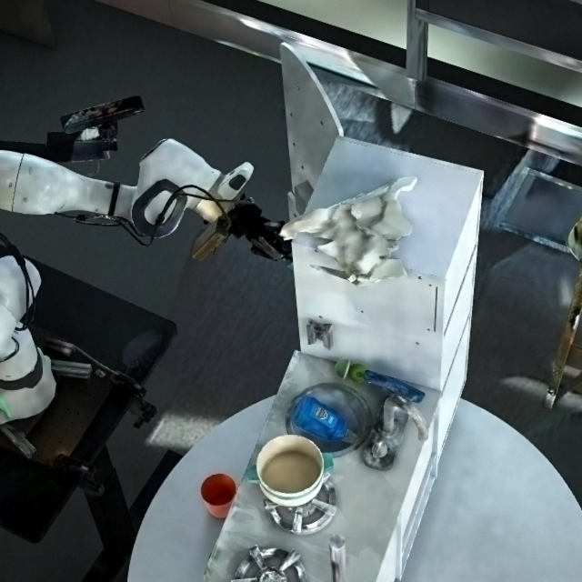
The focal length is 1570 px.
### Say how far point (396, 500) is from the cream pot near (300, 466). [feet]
roughly 0.6 ft

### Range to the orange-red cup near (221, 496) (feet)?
roughly 11.3 ft

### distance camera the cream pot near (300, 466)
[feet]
roughly 9.7 ft

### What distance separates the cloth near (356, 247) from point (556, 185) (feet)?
roughly 7.0 ft

